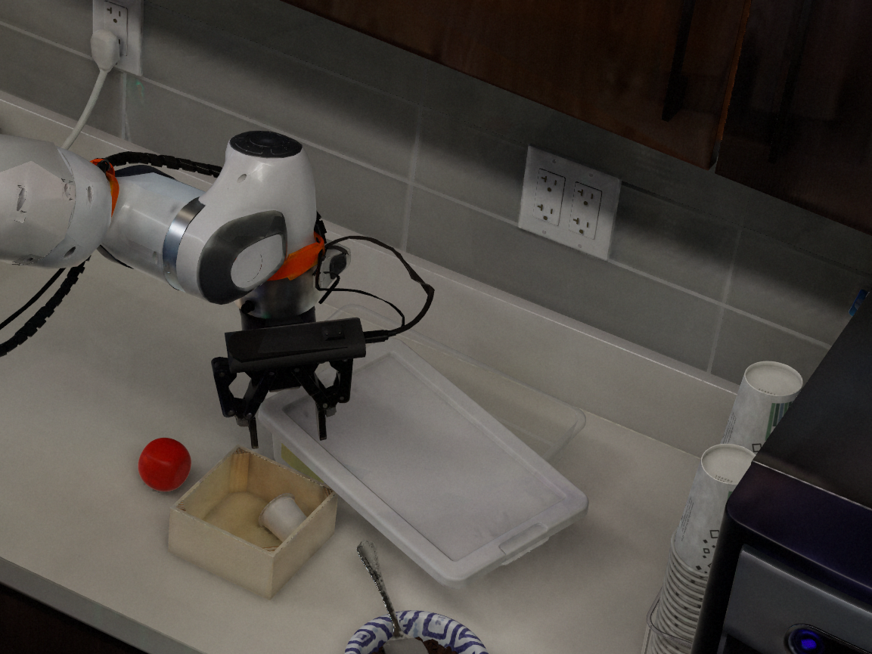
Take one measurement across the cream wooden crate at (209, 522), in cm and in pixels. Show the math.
True size ≈ 15.5 cm
Edges: (188, 490), (316, 551)
Size in pixels = √((316 - 188)² + (551 - 490)²) = 142 px
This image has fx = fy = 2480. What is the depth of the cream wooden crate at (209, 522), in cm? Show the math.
Depth = focal length · true size / size in pixels = 2480 · 15.5 / 142 = 270.7 cm
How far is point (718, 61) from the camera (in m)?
2.21
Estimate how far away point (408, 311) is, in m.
3.00
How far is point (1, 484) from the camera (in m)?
2.75
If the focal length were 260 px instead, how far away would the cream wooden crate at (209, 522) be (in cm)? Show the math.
Depth = focal length · true size / size in pixels = 260 · 15.5 / 142 = 28.4 cm
